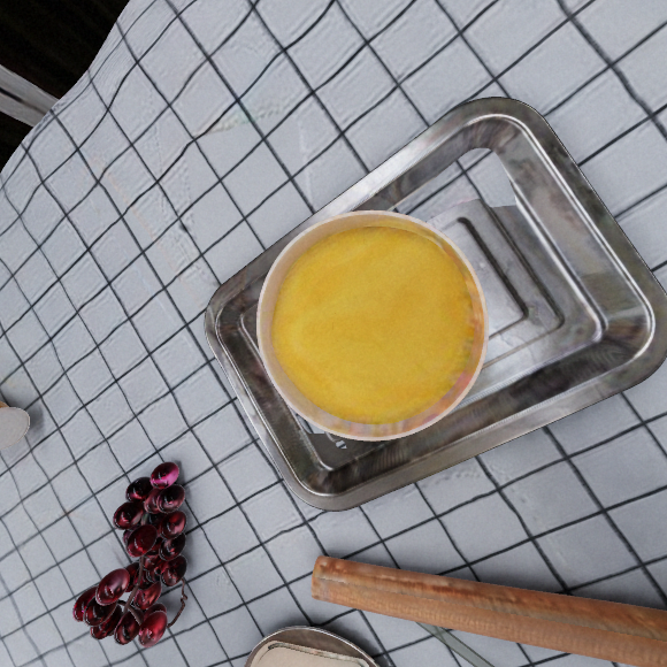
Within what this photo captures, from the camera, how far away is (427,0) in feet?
0.50

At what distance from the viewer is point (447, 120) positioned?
0.463ft

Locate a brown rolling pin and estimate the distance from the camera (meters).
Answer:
(651, 644), 0.142 meters

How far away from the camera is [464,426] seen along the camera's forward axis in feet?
0.54

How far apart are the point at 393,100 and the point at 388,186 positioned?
6.6 centimetres

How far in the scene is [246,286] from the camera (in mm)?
190

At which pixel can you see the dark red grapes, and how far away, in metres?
(167, 566), 0.238 metres

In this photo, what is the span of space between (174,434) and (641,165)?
0.38 meters

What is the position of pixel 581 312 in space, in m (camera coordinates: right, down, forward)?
(0.153, -0.014, 0.149)

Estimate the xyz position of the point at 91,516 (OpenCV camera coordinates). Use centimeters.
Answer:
(-23.8, 18.1, 28.1)

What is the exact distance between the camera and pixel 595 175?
0.14 m

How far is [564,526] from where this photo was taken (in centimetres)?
16.7

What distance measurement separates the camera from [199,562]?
0.25 meters

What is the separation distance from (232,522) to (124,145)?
0.34 m

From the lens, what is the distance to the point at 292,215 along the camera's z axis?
7.54 inches

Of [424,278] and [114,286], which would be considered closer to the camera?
[424,278]

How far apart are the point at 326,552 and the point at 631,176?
328 millimetres

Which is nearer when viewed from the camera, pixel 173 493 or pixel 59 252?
pixel 173 493

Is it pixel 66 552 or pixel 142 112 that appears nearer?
pixel 142 112
